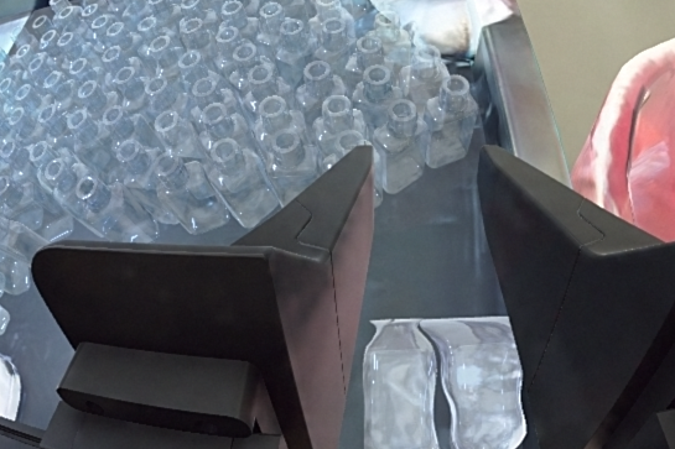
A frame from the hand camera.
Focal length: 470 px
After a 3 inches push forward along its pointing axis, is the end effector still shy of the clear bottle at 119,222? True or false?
true
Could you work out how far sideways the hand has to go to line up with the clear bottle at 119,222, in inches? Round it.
left 7
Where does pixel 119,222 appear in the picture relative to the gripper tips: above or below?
below
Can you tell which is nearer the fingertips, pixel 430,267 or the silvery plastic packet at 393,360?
silvery plastic packet at 393,360
